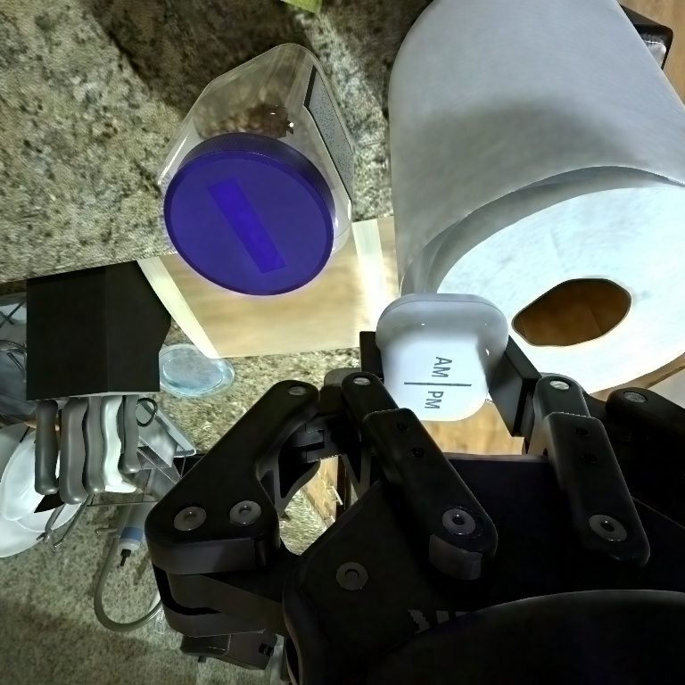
Q: Depth to the dish rack at (x=164, y=437), please.
A: 98.2 centimeters
B: 205.4 centimeters
C: 47.0 centimeters
A: A
Q: depth from camera for the kitchen knife at (x=73, y=458)
A: 57.6 centimeters
B: 35.4 centimeters
A: A
Q: Does the pill box at (x=441, y=370) sit beyond the 6.5 centimeters mark from the camera?
A: No
B: Yes
A: B
Q: Is it more than 200 centimeters from the camera to point (x=169, y=442)?
A: Yes
B: No
A: B
Q: Of the two, point (x=521, y=145) and point (x=138, y=684), which one is farther back?
A: point (x=138, y=684)
B: point (x=521, y=145)
A: A
Q: How far from the dish rack at (x=164, y=437) is the kitchen knife at (x=73, y=458)?
A: 41.3 centimeters
B: 20.6 centimeters
A: A
